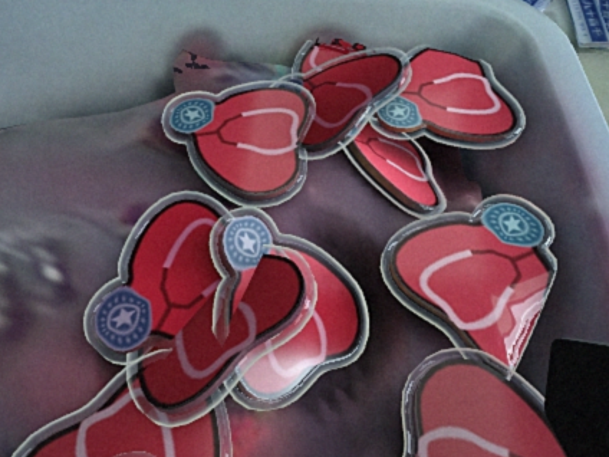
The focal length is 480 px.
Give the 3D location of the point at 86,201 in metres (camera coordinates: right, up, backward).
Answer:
(-0.086, 0.011, -0.180)

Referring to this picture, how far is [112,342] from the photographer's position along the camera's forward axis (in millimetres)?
126

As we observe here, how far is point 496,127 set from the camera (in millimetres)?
175

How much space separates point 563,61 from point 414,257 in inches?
4.04

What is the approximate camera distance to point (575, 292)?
0.147 metres

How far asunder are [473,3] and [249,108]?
10.7 cm

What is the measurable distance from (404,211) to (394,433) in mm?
73

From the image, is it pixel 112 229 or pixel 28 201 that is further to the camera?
pixel 28 201

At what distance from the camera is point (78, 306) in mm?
145

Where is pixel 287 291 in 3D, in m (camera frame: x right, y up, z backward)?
(-0.006, -0.016, -0.128)

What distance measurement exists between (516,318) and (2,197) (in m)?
0.207

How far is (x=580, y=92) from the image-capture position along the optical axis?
17.4 cm

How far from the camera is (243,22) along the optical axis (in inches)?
8.01

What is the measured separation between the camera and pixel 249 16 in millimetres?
202

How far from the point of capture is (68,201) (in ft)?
0.599
